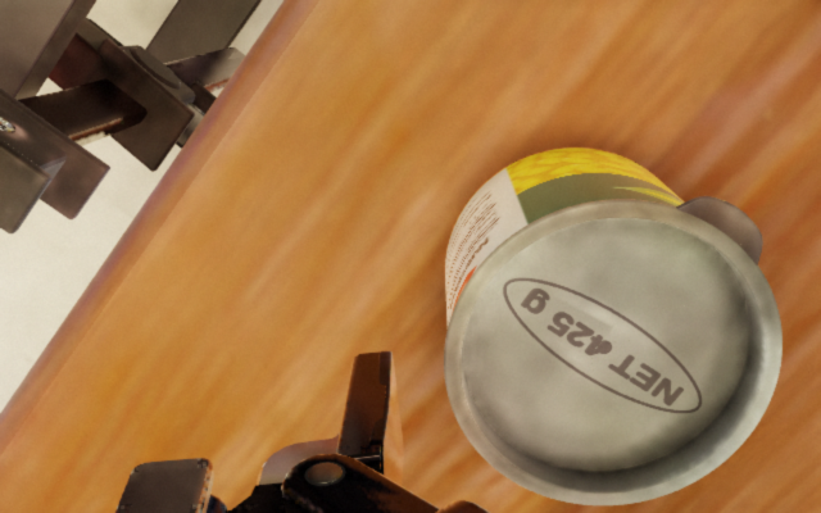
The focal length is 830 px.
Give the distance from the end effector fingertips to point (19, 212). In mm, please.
Around 128 mm, I'd say.
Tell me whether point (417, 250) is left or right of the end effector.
My answer: left.
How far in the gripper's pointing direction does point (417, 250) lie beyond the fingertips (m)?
Approximately 0.053 m.
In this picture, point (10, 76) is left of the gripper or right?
My answer: left.
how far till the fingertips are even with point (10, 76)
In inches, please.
Estimated 2.4 in.
